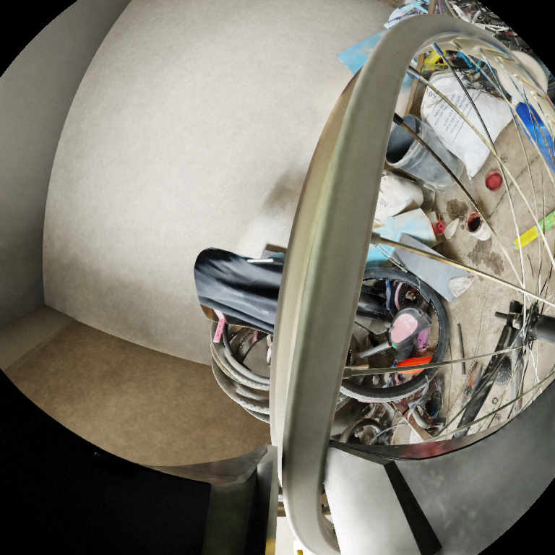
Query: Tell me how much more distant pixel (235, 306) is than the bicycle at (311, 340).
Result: 84.7 centimetres
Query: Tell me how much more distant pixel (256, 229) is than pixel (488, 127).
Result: 82.5 centimetres
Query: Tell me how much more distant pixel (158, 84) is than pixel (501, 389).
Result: 59.3 centimetres
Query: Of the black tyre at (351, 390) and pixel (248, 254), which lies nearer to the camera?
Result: the black tyre at (351, 390)
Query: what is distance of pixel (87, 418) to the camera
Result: 80.7 centimetres
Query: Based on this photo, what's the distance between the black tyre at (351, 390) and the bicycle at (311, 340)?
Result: 93.2 centimetres
